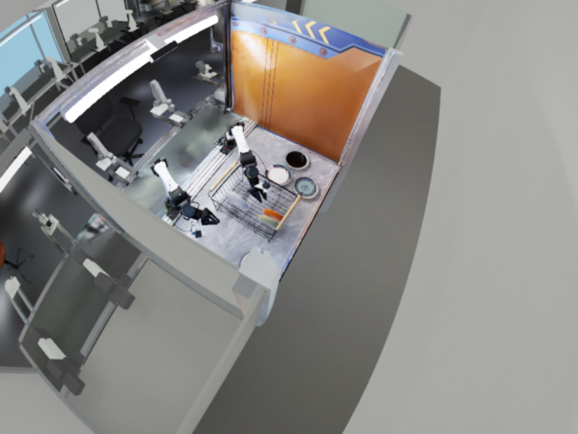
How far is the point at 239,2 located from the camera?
1194mm

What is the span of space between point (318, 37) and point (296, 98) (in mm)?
486

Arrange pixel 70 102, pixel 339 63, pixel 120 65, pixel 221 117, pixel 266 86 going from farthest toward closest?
pixel 221 117 → pixel 266 86 → pixel 339 63 → pixel 120 65 → pixel 70 102

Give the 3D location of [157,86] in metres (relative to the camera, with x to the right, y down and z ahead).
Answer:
(-1.024, -1.018, 1.678)

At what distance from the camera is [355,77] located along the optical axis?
129.3 centimetres

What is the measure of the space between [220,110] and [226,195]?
925mm

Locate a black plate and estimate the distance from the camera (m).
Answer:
[296,163], 1.837 m

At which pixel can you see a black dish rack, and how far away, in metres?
(278, 229), 1.376 metres

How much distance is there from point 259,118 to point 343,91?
78.1 cm

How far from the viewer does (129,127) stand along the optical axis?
2.189 m

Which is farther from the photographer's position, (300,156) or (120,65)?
(300,156)

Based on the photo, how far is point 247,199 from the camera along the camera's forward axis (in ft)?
5.464

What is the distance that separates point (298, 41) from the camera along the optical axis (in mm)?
1270

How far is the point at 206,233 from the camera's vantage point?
1.525m

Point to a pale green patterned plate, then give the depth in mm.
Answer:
(308, 187), 1755 mm

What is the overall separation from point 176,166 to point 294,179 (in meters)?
0.847

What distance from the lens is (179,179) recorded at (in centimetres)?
166.7

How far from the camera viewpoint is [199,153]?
70.22 inches

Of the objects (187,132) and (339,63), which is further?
(187,132)

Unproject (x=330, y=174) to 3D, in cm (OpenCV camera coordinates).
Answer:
(30.1, -30.7, 184.8)
